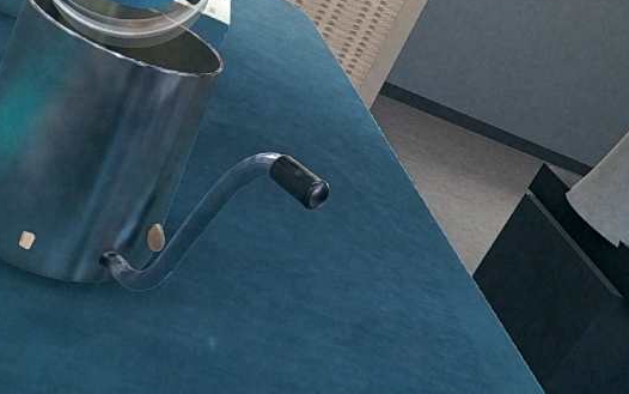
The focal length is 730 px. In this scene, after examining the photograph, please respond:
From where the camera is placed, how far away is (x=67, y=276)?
0.23m

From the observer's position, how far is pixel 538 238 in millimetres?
565

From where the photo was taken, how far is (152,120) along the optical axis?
8.56 inches

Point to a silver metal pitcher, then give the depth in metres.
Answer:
[96,129], 0.212 metres

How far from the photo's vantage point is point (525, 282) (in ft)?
1.85

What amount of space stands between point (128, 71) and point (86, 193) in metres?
0.04

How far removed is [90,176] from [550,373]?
1.275ft

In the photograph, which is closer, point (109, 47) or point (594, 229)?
point (109, 47)

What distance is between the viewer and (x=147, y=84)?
0.21 metres

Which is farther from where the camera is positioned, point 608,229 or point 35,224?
point 608,229

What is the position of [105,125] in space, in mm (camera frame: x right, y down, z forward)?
(-61, -21, 212)

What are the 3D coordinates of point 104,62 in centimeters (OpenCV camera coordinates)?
(-5.9, -3.8, 20.4)

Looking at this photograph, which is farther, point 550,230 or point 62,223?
point 550,230

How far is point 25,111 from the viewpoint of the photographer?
21.3 centimetres

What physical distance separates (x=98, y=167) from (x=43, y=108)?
23mm

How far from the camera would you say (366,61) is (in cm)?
125.2

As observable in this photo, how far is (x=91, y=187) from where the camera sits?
0.22 metres

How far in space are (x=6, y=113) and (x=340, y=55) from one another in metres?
1.05
